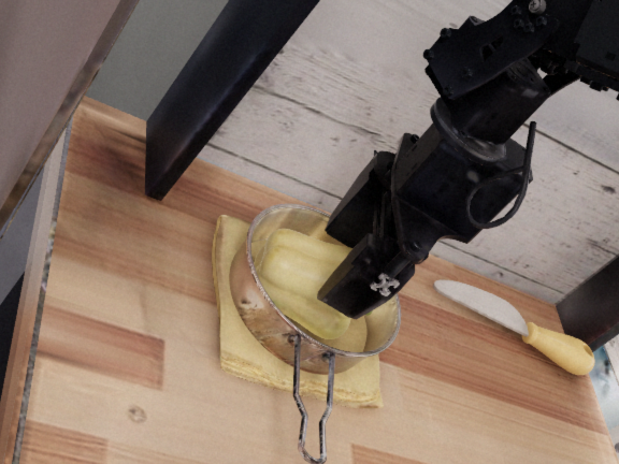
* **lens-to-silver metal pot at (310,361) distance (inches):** 18.1
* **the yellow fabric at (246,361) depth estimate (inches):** 17.7
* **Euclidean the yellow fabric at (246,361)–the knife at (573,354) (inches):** 10.6
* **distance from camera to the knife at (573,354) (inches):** 24.2
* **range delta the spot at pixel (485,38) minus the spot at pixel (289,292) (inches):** -3.4
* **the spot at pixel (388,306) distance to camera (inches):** 20.0
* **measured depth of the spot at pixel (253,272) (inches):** 17.8
